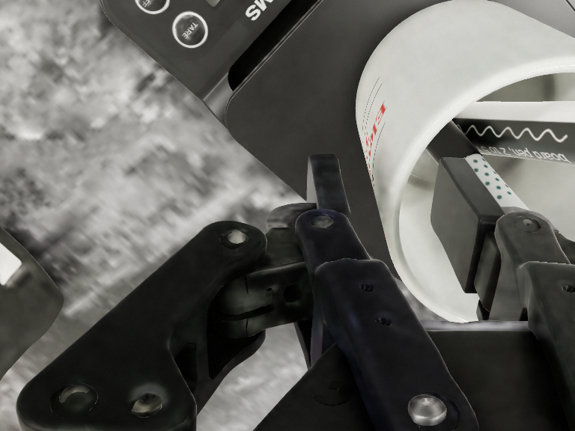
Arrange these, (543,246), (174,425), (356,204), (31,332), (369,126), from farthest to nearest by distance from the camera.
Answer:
(31,332)
(356,204)
(369,126)
(543,246)
(174,425)

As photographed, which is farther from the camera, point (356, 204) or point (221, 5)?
point (356, 204)

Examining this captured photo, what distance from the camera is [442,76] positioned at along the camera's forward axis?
15.7 centimetres

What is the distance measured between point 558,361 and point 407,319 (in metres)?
0.022

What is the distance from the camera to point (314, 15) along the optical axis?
223 mm

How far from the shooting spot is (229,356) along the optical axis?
0.398 feet

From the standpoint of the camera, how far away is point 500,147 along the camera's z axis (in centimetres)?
18.8

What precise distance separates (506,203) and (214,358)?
10.6cm

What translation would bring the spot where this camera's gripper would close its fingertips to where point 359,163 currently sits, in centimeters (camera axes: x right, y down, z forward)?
(0.2, -1.3, 8.0)

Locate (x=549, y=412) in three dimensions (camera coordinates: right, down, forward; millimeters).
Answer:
(37, 28, 84)

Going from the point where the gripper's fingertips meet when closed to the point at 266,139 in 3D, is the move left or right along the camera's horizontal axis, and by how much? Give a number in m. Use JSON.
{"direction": "left", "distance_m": 0.037}

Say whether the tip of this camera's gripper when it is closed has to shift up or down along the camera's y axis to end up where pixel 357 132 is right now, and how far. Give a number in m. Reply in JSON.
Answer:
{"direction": "up", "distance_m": 0.025}

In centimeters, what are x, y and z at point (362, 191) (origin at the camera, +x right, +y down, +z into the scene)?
(3.3, -1.1, 25.8)

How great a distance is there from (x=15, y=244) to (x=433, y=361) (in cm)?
26.2

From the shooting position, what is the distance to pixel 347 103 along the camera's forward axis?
0.240 m

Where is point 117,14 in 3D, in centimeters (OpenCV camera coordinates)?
(-6.8, -8.0, 23.7)

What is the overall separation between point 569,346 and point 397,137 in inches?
3.32

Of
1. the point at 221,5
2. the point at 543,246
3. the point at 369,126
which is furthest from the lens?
the point at 221,5

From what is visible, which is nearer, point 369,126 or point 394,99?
point 394,99

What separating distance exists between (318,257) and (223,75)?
0.154m

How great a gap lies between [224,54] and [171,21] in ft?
0.081

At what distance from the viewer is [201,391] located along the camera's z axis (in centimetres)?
11.1

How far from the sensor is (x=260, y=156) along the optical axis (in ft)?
0.823

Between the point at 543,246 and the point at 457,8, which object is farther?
the point at 457,8

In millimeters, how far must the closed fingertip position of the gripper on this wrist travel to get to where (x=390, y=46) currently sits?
65

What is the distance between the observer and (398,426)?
0.073 m

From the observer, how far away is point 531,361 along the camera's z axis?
0.094 metres
